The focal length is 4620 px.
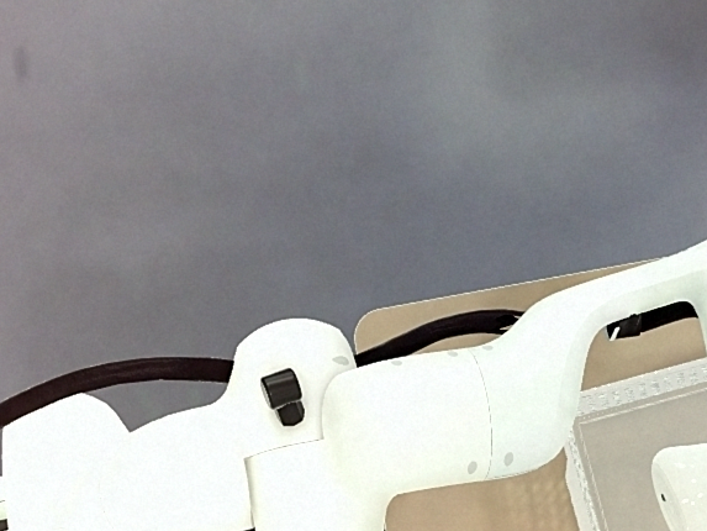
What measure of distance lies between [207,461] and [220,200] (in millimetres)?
1471

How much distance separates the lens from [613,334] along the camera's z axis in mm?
3867

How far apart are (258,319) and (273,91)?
0.868 ft

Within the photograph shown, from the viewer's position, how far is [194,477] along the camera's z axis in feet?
12.529

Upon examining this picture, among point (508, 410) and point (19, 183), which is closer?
point (508, 410)

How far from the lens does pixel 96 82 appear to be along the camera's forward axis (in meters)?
5.320

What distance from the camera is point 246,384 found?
383.1cm

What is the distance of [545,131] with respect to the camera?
17.223ft

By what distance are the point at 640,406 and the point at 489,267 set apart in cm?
97.9

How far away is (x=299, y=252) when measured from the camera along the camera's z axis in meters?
5.254

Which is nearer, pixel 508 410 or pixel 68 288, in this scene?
pixel 508 410

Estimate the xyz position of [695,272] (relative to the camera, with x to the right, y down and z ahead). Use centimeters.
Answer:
(28.5, 0.6, 384.6)

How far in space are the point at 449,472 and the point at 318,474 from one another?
0.364 ft

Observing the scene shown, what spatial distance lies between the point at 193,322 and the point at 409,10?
436mm

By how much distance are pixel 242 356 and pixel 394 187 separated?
1.432m

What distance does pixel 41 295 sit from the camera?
527.9 centimetres

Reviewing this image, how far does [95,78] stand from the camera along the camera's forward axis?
209.49 inches

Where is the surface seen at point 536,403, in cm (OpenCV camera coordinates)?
(14.9, 11.2, 376.3)

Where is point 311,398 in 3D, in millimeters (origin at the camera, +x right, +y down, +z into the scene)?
(-35, 109, 3808)

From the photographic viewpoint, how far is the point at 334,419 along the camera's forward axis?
379.0cm

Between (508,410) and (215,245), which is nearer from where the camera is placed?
(508,410)
